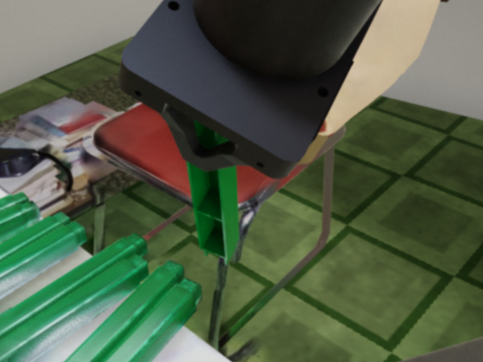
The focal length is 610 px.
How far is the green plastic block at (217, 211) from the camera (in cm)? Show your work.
Actual size ≈ 2.5 cm
Edges: (194, 213), (237, 210)
Size in the image = √((237 - 194)² + (213 - 210)²) = 43 px
Distance from the camera = focal length × actual size / size in the image = 610 × 2.5 / 43 = 35.5 cm
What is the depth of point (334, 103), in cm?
81.5
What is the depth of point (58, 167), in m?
1.364
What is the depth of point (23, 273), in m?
0.497
